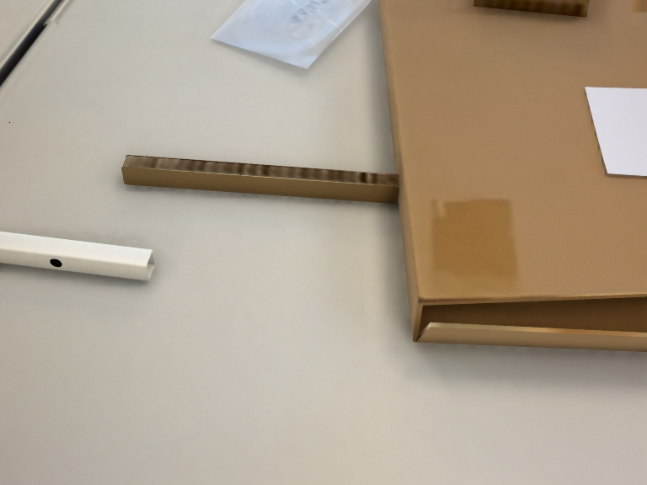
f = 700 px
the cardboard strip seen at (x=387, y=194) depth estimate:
518 mm.
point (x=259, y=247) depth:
485 mm.
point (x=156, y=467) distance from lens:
369 mm.
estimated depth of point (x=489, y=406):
407 mm.
